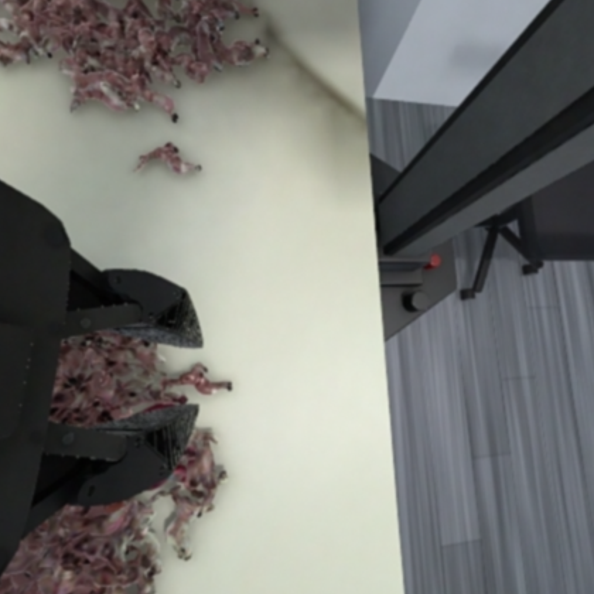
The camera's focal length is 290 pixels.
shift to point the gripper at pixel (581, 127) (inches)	13 right / 9 up
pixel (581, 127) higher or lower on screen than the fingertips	higher
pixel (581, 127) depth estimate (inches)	11
